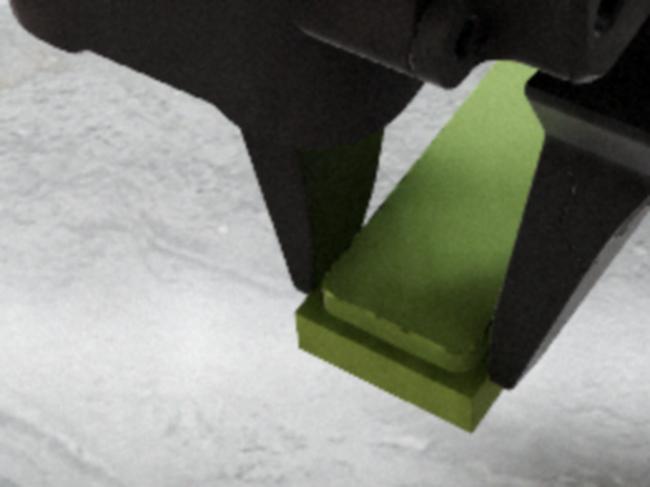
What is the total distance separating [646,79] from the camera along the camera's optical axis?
220 mm

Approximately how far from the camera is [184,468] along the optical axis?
345mm

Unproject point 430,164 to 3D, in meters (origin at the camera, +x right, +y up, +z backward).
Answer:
(0.017, 0.013, -0.298)

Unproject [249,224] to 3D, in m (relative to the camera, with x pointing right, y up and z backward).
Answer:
(-0.015, 0.004, -0.377)

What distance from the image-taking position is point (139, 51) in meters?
0.18

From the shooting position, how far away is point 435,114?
38.9cm

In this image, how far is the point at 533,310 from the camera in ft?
0.86

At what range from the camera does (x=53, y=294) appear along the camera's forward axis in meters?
0.37

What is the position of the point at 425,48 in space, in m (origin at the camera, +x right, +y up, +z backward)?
(0.008, 0.016, -0.157)

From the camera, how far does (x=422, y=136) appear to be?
386mm

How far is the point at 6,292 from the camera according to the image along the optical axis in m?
0.37

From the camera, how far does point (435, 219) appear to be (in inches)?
11.44
